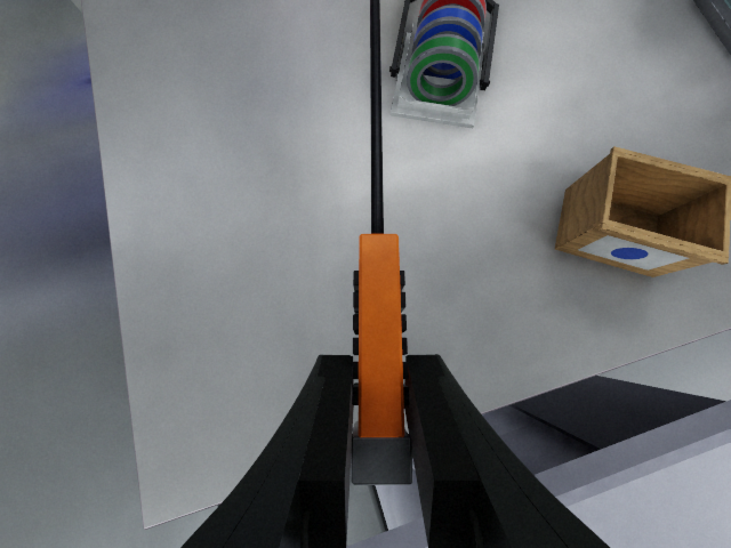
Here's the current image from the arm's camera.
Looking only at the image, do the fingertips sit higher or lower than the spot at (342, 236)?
lower
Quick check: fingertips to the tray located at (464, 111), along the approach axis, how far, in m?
about 0.150 m
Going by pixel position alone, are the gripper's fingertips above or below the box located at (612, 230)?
below
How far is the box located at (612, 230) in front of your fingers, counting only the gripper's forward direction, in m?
about 0.068 m
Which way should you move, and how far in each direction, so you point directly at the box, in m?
0.125 m to the right, 0.042 m up
